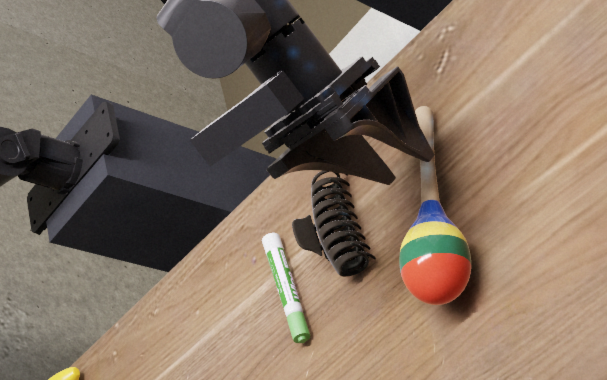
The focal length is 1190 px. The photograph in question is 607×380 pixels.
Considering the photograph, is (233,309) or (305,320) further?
(233,309)

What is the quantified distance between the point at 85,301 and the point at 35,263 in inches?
4.43

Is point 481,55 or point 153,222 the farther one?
point 153,222

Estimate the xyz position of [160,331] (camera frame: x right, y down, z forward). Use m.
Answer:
(-0.153, 0.152, 1.275)

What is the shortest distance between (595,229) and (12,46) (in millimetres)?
1791

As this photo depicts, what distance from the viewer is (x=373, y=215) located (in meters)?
1.06

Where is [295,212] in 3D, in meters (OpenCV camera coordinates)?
(-0.008, 0.022, 1.150)

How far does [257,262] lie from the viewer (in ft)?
3.86

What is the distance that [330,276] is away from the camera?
108.8 centimetres

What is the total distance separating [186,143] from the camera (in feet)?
5.26

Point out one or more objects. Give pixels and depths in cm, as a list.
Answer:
- green marker cap (300, 323): 108.4 cm
- colourful maraca (438, 252): 92.4 cm

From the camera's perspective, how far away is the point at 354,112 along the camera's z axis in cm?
88.0

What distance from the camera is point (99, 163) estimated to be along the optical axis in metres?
1.47

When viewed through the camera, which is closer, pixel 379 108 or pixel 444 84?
pixel 379 108

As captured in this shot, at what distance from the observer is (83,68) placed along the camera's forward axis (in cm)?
255.5

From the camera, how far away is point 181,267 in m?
1.27

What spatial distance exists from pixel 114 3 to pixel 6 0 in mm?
328

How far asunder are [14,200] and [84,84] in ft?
1.41
